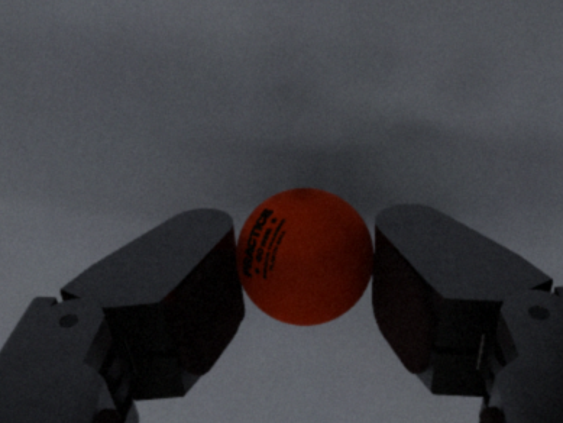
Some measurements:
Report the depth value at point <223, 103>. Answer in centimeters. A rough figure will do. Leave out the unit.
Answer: 20
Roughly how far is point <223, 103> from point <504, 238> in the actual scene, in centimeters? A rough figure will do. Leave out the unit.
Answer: 12
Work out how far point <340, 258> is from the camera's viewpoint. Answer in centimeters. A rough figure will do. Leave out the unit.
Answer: 14
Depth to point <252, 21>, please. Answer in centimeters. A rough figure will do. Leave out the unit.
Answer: 19
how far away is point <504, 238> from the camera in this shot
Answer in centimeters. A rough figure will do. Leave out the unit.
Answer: 21
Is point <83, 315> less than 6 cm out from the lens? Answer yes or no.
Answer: No.
